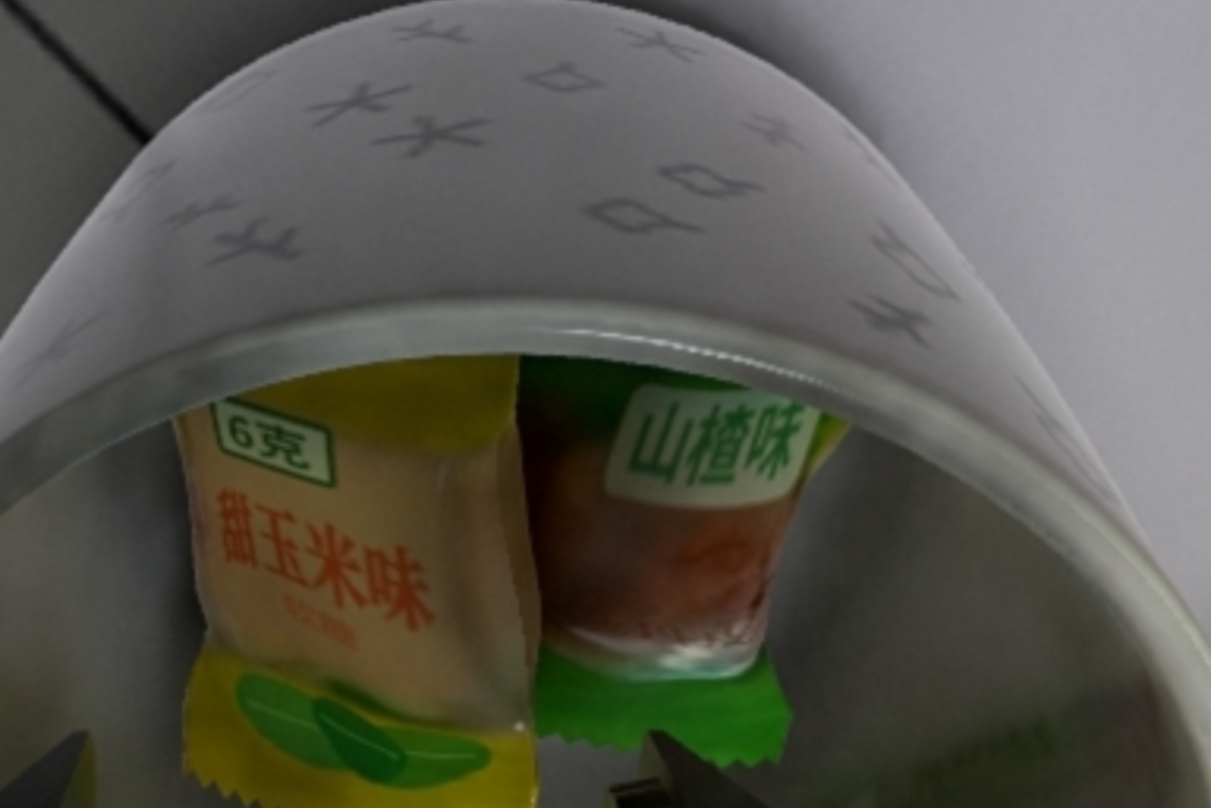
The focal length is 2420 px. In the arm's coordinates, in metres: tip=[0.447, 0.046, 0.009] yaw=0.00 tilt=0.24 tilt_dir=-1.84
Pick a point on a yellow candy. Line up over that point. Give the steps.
Yellow candy: at (309, 708)
Going straight down, the gripper lands at: (377, 648)
Gap right in the picture ≈ -0.005 m
Gap up in the picture ≈ -0.010 m
Picture right, in the arm's axes = (cos(yaw), sin(yaw)) = (cos(0.00), sin(0.00)) = (1.000, 0.000)
Picture up, in the arm's axes = (-sin(yaw), cos(yaw)) = (0.000, 1.000)
Move = gap right × picture right + gap up × picture up = -0.005 × (1.000, 0.000) + (-0.010) × (0.000, 1.000) = (-0.005, -0.010) m
Goal = tip + move = (0.447, 0.046) + (-0.005, -0.010) = (0.442, 0.036) m
Length of the move = √((-0.005)² + (-0.010)²) = 0.011 m
Lined up before the move (within 0.02 m)? 0.011 < 0.02, so yes
